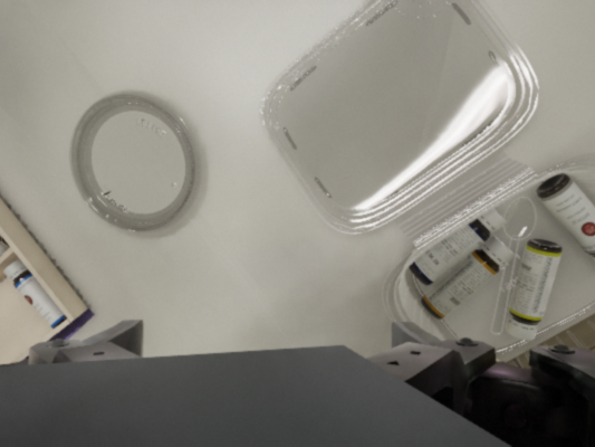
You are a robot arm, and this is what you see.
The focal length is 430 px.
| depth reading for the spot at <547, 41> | 31.4 cm. |
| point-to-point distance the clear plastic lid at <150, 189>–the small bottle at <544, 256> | 33.0 cm. |
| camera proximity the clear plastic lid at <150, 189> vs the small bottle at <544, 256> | The small bottle. |
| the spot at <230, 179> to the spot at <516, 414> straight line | 31.1 cm. |
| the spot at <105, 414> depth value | 2.7 cm. |
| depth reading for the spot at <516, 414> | 10.1 cm. |
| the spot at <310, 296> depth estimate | 39.4 cm. |
